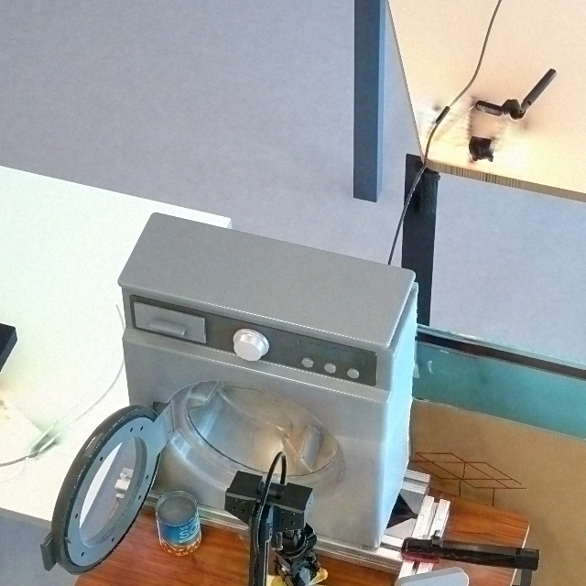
> Compute the real length of the washing machine soap drawer at (x=168, y=320). Answer in metres.
0.10 m or so.
> Along the viewing direction, how far away is the grey washing machine at (x=320, y=349) (metres)?
About 2.75 m.
> Quick one: is the washing machine dial at (x=252, y=348) under 0.1 m wide?
Yes.
> How far back from the lens is the washing machine dial at (x=252, y=348) (metres)?
Approximately 2.77 m.
> Does the washing machine soap drawer at (x=168, y=320) measure less than 0.06 m from side to side?
Yes.
> Can you tell how far the washing machine soap drawer at (x=168, y=320) is from the camera (metres)?
Looks like 2.81 m.
